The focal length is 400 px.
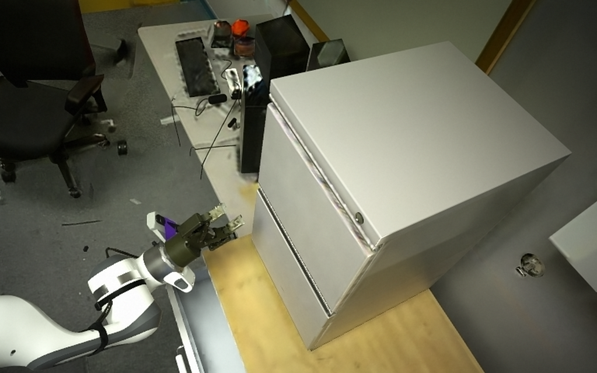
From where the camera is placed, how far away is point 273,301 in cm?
121.5

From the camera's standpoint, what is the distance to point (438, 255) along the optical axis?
94.1 cm

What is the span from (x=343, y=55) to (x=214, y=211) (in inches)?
38.58

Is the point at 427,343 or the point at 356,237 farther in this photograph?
the point at 427,343

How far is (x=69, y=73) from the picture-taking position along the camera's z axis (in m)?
2.155

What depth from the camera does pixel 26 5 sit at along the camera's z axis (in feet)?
5.927

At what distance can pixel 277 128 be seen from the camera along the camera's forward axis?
81.6cm

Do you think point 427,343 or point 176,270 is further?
point 427,343

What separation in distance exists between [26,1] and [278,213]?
1.686m

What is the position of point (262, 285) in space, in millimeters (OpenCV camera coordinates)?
(-111, 305, 1240)

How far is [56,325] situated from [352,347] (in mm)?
784

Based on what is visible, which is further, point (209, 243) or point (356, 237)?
point (209, 243)

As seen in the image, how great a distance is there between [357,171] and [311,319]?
0.488m

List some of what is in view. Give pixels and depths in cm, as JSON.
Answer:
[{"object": "black box", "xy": [275, 45], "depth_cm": 136.2}, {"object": "filing cabinet", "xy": [337, 166], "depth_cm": 66.9}, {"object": "keyboard", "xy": [199, 72], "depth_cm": 198.1}, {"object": "socket strip", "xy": [229, 76], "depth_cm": 197.7}]

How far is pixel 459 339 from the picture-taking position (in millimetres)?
1235

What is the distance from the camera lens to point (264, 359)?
1.115 metres

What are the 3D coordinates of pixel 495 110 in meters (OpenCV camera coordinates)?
(0.403, -0.155, 0.823)

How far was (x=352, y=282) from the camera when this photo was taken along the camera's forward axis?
735 mm
